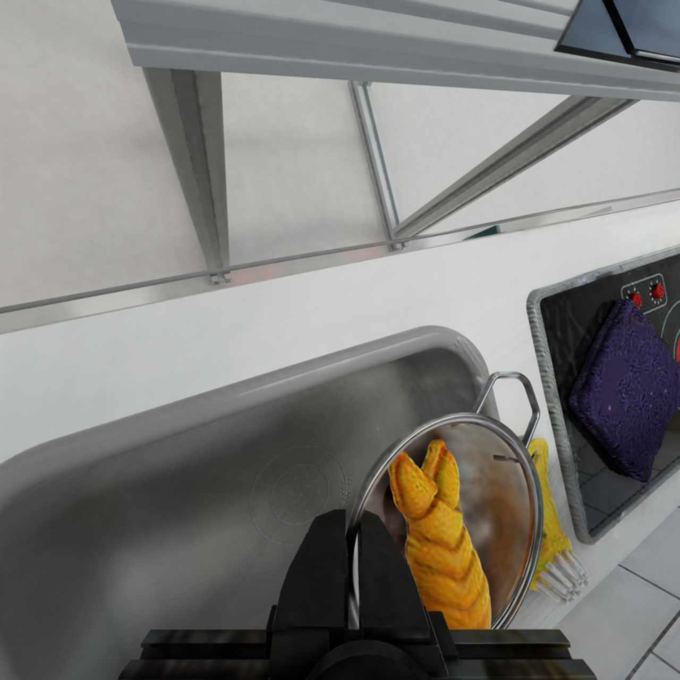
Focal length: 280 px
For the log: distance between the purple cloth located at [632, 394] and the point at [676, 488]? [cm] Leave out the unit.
13.6

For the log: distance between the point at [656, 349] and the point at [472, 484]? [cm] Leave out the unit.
21.1

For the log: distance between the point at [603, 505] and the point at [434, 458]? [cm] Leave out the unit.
18.9

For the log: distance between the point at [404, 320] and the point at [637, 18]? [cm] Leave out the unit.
19.2

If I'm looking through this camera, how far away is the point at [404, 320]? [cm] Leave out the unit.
15.8

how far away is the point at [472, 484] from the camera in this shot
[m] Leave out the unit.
0.141

